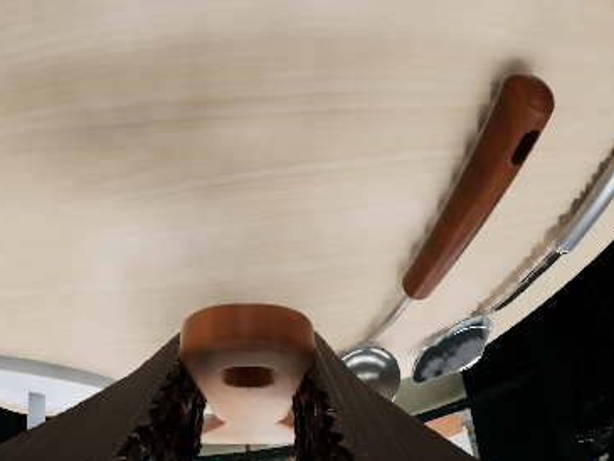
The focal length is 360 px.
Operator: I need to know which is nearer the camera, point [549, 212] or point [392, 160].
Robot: point [392, 160]
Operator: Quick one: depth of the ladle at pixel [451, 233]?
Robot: 14.0 centimetres
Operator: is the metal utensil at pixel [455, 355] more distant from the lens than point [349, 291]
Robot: yes
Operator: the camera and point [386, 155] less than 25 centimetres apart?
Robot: yes
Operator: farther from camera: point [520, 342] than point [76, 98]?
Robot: yes
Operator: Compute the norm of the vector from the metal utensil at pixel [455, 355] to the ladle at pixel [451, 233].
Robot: 29.7 centimetres
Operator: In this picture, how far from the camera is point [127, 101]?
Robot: 7.8 centimetres
